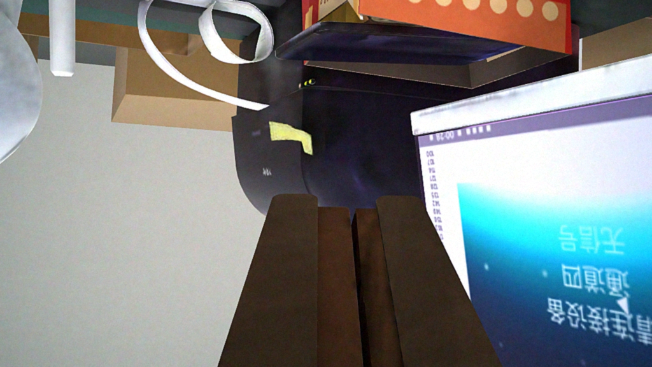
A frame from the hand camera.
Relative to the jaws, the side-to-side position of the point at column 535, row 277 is 0.11 m to the right.
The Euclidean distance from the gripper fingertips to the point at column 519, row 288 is 0.32 m.
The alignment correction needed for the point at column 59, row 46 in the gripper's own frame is 0.12 m to the left and 0.04 m down.
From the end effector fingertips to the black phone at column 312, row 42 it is 0.35 m.
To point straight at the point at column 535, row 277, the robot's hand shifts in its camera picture down.
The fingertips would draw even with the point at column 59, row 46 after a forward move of 0.25 m.
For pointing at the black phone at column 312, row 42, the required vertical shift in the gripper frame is down.
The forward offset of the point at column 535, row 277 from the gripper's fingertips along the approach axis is 0.24 m.
